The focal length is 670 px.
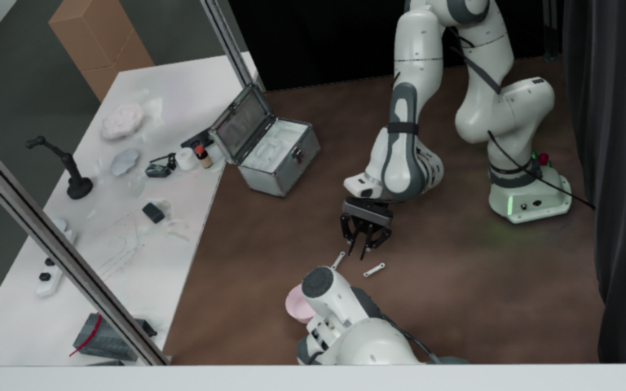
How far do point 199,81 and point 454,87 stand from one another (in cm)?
111.1

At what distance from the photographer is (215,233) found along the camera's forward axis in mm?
2207

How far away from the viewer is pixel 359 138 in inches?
91.31

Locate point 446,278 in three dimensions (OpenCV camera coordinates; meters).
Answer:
(0.363, 0.228, 1.830)

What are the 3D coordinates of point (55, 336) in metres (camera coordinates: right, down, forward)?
(-0.806, 0.441, 2.105)

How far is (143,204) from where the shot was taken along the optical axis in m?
2.418

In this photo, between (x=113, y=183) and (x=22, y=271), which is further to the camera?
(x=113, y=183)

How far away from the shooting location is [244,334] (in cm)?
189.8

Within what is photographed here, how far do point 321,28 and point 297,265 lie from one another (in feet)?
2.988

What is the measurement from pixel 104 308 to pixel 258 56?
123.9cm

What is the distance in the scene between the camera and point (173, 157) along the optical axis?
251.9 cm

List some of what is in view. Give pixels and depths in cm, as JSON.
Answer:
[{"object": "jointed stand", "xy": [77, 186], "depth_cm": 253.7}, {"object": "silver case", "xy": [248, 124], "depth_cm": 228.8}]

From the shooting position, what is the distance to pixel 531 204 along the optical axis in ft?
6.071

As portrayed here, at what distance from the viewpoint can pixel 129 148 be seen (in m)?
2.642

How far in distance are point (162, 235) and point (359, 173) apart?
697mm

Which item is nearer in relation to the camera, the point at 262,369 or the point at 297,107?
the point at 262,369

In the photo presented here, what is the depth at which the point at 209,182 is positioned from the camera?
94.30 inches

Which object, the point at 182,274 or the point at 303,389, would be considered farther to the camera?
the point at 182,274
